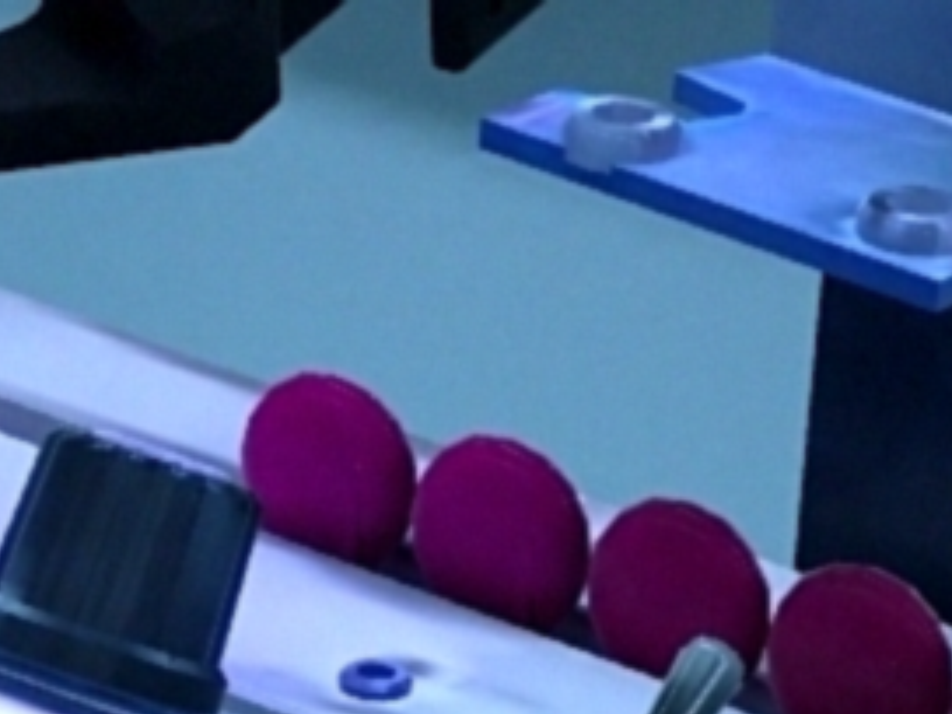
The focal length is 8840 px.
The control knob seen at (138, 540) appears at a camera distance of 72.4 cm.
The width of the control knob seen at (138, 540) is 2.0 cm.
